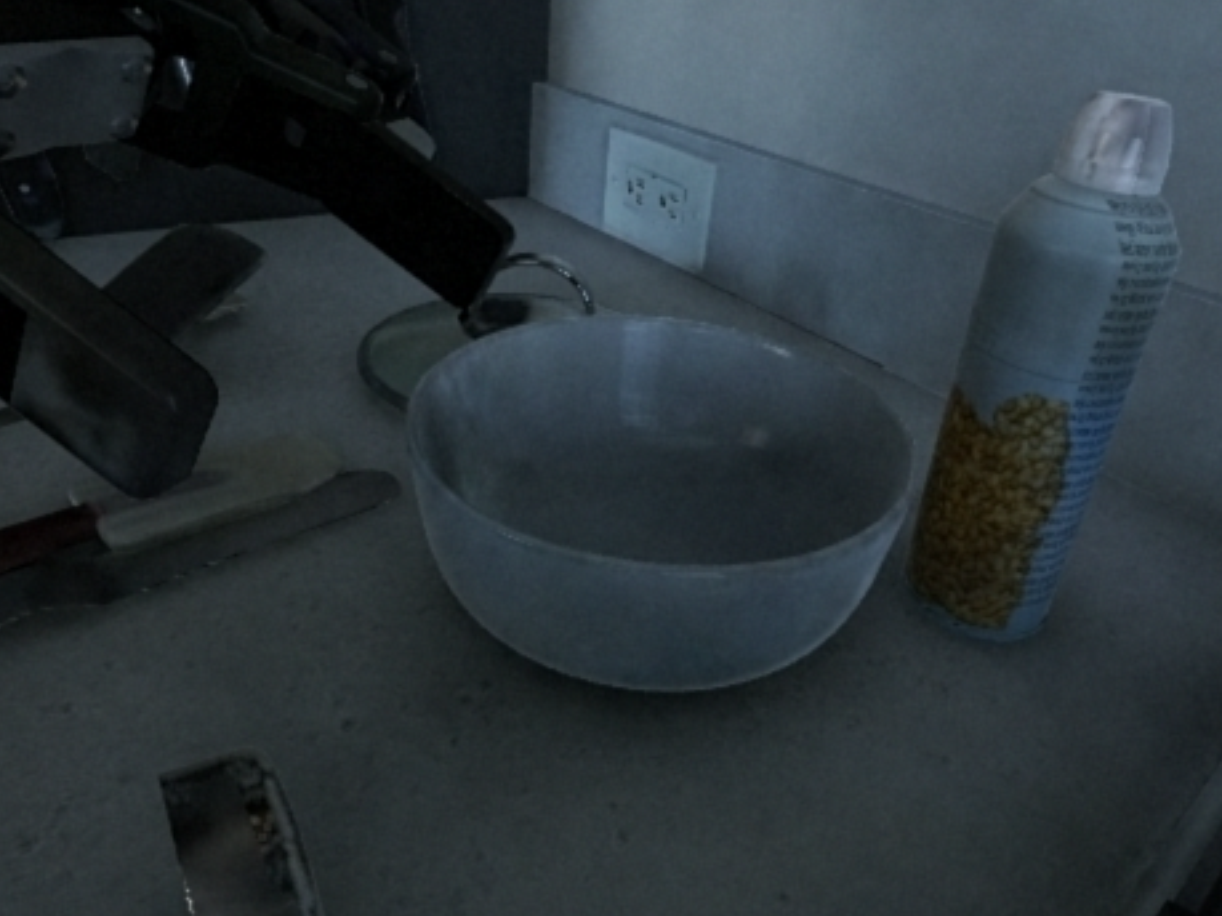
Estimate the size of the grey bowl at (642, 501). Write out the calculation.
Actual size: about 15.2 cm
Edges: (417, 501), (910, 501)
Size in pixels = 910 - 417 = 493 px
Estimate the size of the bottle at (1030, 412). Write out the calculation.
Actual size: about 16.2 cm
Edges: (958, 630), (1104, 192)
Size in pixels = sqrt((1104 - 958)^2 + (630 - 192)^2) = 462 px
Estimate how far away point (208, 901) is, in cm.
15.5
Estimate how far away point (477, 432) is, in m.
0.351
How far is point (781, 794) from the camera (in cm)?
25.2
